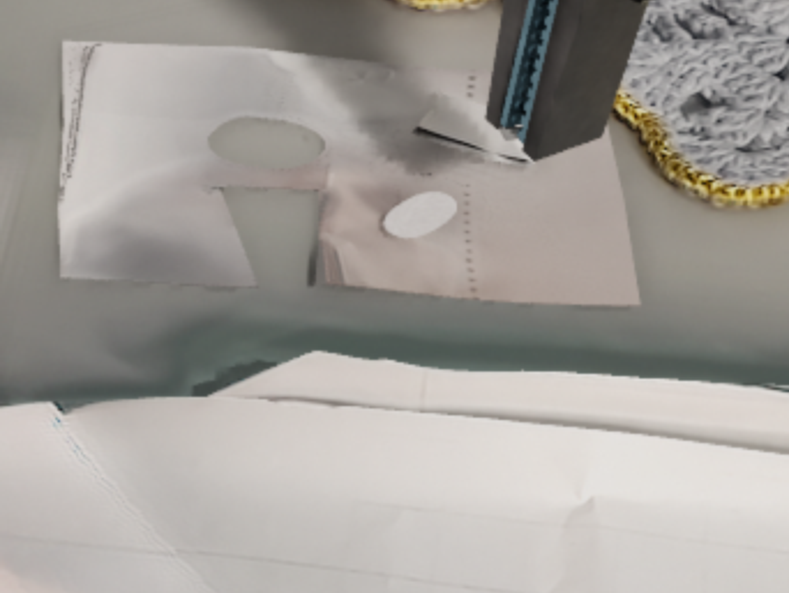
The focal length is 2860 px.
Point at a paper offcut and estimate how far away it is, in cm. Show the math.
Pixel: (568, 201)
Edges: (62, 158), (620, 187)
Apparent size = sqrt((620 - 62)^2 + (187 - 158)^2) = 559 px
Actual size ≈ 14.5 cm
Distance from the camera = focal length * actual size / apparent size = 2860 * 14.5 / 559 = 74.2 cm
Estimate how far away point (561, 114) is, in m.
0.695
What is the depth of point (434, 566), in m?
0.626
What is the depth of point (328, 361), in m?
0.660
